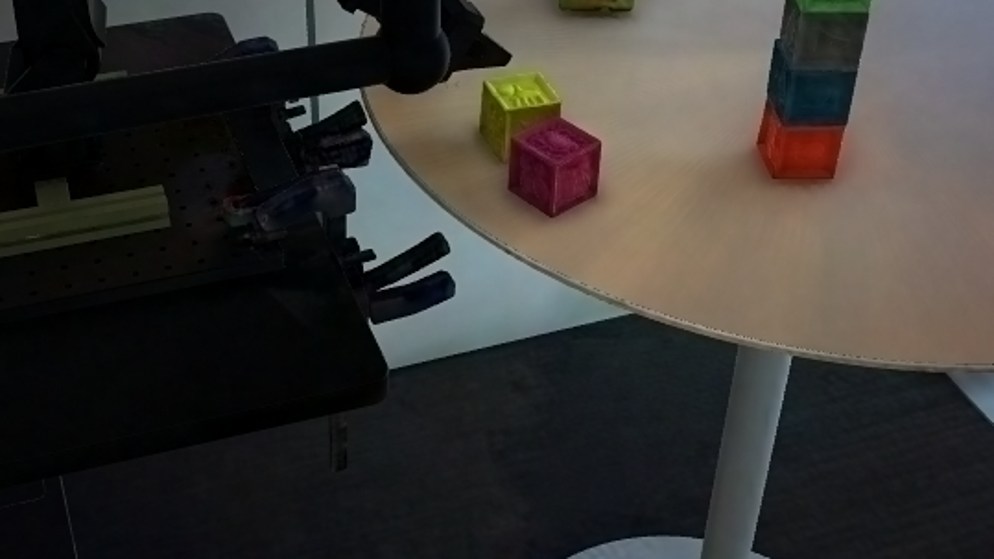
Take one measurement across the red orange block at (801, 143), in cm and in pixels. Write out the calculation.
True span ~ 7.5 cm
Opposite edges: (758, 134), (838, 152)
Span in the image = sqrt((838 - 758)**2 + (152 - 134)**2) = 82 px
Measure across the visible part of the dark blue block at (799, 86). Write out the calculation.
True span ~ 7.4 cm
Opposite edges: (769, 80), (851, 97)
Span in the image = sqrt((851 - 769)**2 + (97 - 80)**2) = 84 px
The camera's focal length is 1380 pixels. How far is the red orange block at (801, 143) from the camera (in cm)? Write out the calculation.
Distance = focal length * true span / span in the image = 1380 * 7.5 / 82 = 126.2 cm
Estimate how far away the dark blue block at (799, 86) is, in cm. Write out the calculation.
Distance = focal length * true span / span in the image = 1380 * 7.4 / 84 = 121.6 cm
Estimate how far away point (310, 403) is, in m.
0.97
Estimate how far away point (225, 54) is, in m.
1.28
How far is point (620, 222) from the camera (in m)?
1.13
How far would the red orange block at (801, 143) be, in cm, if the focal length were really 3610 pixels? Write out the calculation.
Distance = focal length * true span / span in the image = 3610 * 7.5 / 82 = 330.2 cm
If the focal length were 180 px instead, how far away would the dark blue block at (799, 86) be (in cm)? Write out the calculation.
Distance = focal length * true span / span in the image = 180 * 7.4 / 84 = 15.9 cm
